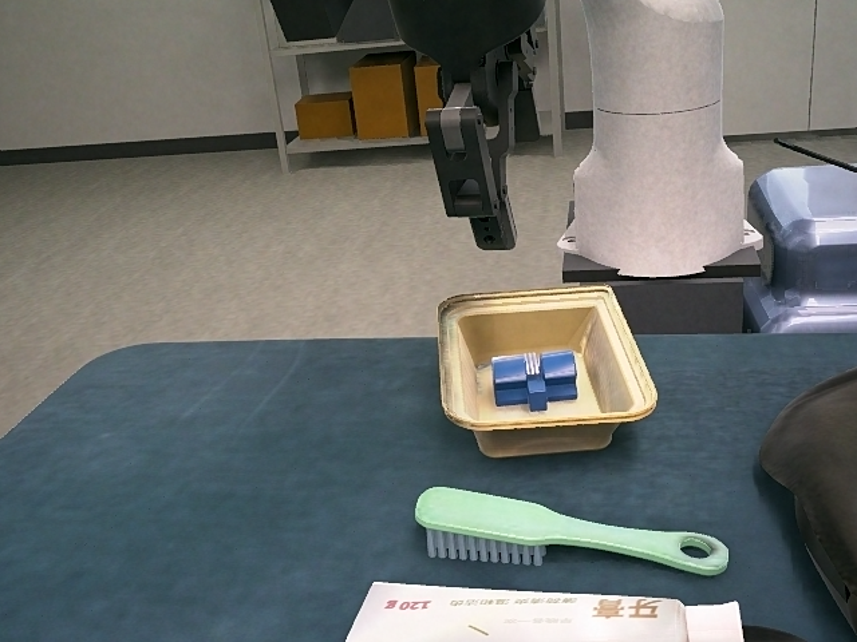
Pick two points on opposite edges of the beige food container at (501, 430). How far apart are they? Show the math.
Physical size ≈ 13.2 cm
Opposite edges: (440, 379), (643, 362)
Apparent size = √((643 - 440)² + (379 - 362)²) = 204 px
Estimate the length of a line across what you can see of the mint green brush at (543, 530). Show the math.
Physical size ≈ 16.3 cm
Opposite edges: (416, 520), (725, 546)
Apparent size = √((725 - 416)² + (546 - 520)²) = 310 px
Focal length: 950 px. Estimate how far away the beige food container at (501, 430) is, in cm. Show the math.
Distance from the camera = focal length · physical size / apparent size = 950 · 13.2 / 204 = 61.5 cm
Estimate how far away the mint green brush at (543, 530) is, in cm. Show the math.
Distance from the camera = focal length · physical size / apparent size = 950 · 16.3 / 310 = 50.0 cm
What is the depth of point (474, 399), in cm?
66.0
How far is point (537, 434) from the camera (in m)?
0.585
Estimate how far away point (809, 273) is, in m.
0.855
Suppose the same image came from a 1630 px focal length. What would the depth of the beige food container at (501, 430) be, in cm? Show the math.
Distance from the camera = focal length · physical size / apparent size = 1630 · 13.2 / 204 = 105.5 cm
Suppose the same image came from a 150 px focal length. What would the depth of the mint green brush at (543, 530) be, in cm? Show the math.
Distance from the camera = focal length · physical size / apparent size = 150 · 16.3 / 310 = 7.9 cm
